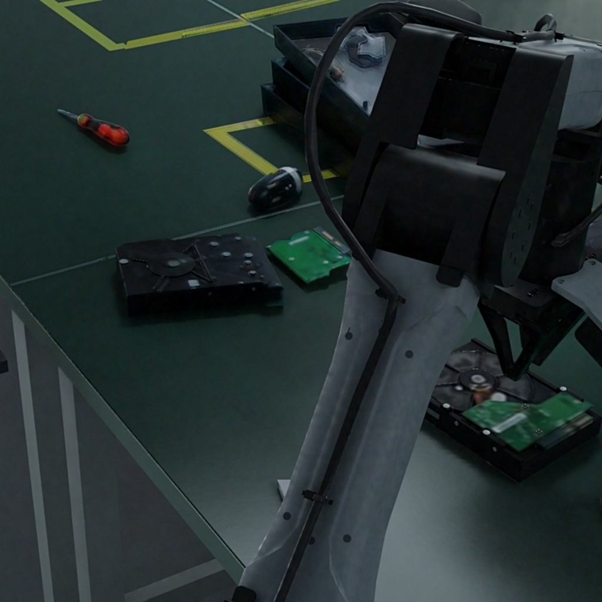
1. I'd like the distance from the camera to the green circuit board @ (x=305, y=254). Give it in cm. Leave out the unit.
123.9
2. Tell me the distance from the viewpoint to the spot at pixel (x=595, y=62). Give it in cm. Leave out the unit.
77.7
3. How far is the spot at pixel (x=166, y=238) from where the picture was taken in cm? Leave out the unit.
123.1
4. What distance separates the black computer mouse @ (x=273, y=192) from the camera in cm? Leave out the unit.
132.6
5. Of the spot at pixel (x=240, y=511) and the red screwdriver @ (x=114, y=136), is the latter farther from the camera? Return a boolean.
true
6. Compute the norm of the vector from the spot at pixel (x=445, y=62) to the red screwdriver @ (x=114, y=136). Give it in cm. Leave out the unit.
83.7
